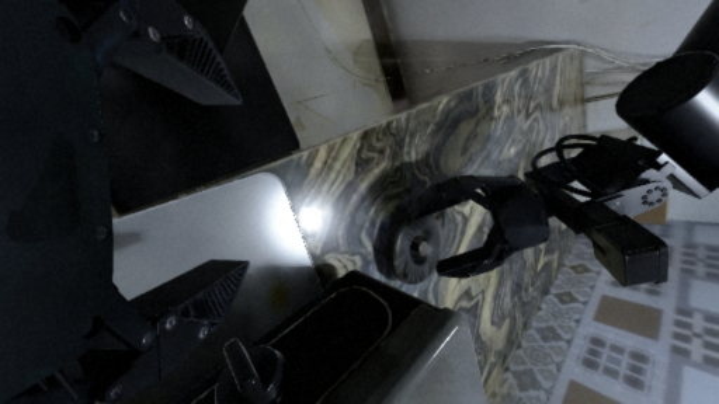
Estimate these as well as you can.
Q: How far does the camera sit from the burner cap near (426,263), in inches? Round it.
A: approx. 15in
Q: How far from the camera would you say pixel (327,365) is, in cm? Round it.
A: approx. 17cm
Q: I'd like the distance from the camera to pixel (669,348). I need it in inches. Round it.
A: approx. 22in
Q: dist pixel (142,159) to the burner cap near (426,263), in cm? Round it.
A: approx. 78cm
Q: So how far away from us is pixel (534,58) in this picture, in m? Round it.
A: approx. 0.96m
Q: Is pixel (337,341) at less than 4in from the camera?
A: no
